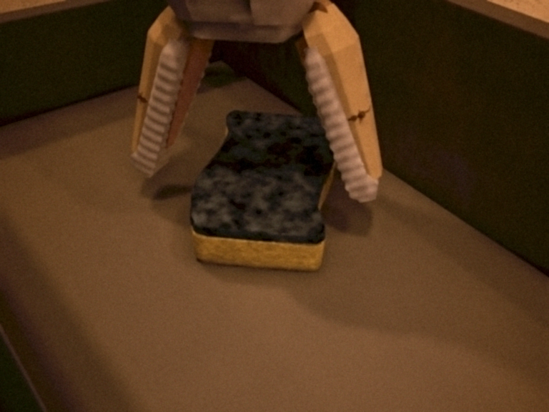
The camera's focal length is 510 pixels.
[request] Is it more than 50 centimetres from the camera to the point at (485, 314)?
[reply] no
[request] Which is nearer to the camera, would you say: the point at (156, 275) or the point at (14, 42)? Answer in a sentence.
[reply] That would be the point at (156, 275).
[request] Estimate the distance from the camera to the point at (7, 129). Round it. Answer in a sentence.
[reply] Its depth is about 36 centimetres.
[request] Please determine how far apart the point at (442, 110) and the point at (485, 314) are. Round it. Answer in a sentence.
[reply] They're about 11 centimetres apart.
